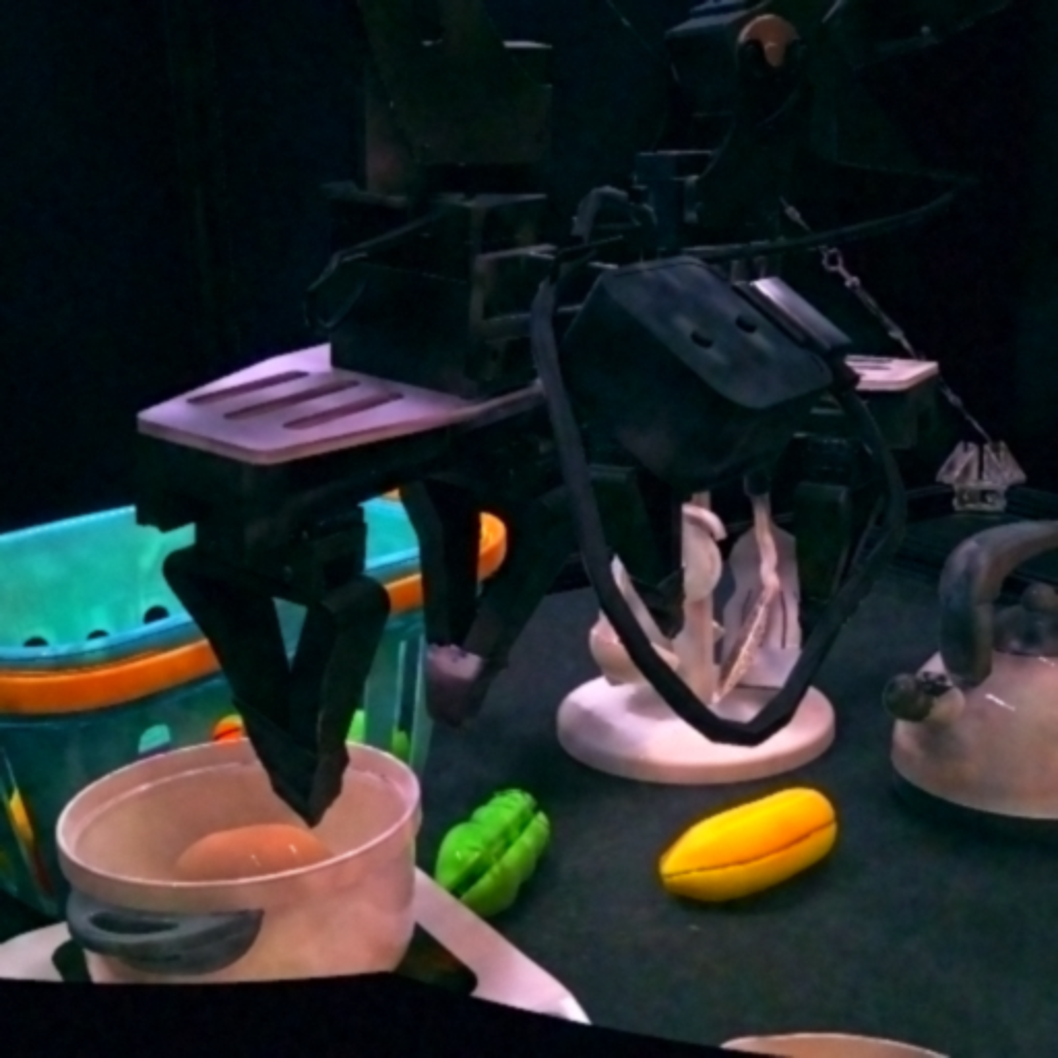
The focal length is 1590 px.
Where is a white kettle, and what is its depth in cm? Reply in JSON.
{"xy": [999, 701], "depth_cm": 66.8}
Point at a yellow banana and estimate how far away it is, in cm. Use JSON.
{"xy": [794, 817], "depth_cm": 62.6}
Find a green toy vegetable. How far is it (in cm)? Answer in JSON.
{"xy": [484, 899], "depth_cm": 60.8}
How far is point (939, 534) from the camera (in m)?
1.16
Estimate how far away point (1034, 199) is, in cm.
117.4
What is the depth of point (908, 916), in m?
0.61
